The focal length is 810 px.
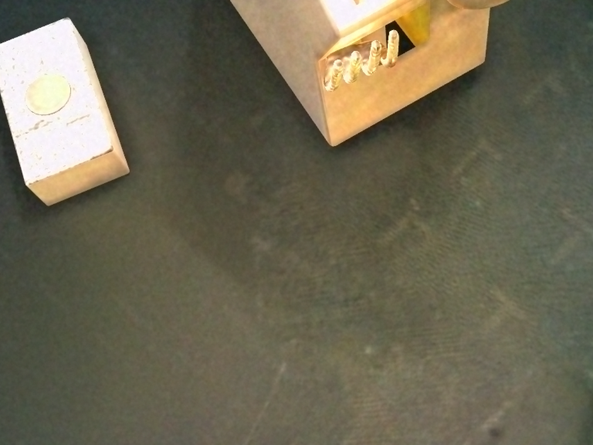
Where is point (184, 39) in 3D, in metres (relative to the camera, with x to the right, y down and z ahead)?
(-0.049, -0.081, 0.360)

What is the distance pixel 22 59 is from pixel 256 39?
9.8 cm

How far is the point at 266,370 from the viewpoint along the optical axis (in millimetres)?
297

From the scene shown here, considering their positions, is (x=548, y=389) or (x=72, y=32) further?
(x=72, y=32)

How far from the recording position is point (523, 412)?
278 millimetres

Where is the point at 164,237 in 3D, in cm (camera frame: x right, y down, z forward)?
(-5.2, 0.6, 32.3)

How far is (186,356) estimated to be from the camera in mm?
303

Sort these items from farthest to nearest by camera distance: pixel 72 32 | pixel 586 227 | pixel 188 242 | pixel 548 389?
pixel 72 32
pixel 188 242
pixel 586 227
pixel 548 389

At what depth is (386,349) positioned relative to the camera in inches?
11.55

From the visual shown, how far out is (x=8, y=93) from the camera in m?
0.335

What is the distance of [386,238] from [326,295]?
0.105 feet

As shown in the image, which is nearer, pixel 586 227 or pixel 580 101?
pixel 586 227

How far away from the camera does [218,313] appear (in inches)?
12.12

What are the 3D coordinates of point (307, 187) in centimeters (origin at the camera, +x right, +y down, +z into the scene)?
(0.4, -1.4, 32.3)

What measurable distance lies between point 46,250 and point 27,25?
0.374ft

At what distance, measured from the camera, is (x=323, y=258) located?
311 mm

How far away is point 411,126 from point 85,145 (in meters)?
0.130

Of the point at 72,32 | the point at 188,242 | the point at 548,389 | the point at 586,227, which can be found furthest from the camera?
the point at 72,32

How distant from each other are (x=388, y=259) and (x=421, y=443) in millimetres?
69

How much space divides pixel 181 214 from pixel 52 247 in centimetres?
5.4

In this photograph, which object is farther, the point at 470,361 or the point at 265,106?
the point at 265,106

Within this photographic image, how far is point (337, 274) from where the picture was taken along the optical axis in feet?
1.008

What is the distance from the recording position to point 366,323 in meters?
0.298
